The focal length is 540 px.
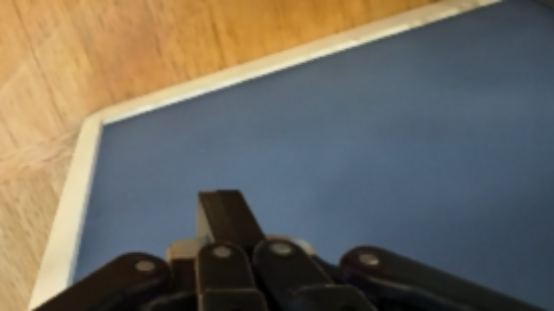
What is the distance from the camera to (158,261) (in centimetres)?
11.6

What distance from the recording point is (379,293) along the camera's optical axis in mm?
123

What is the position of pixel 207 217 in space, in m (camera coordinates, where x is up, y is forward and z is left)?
(-0.017, 0.148, 0.020)

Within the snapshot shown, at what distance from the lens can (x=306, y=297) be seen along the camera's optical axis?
104mm

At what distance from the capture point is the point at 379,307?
0.414 feet

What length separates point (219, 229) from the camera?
0.464 ft

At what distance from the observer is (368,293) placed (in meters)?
0.125

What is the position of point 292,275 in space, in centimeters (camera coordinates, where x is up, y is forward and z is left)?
(-2.6, 11.8, -0.2)

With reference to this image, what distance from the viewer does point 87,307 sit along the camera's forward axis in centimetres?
9.6

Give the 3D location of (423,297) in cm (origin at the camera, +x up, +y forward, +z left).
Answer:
(-2.9, 11.9, -2.8)

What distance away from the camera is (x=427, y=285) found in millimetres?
120

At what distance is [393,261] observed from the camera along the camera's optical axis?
129mm
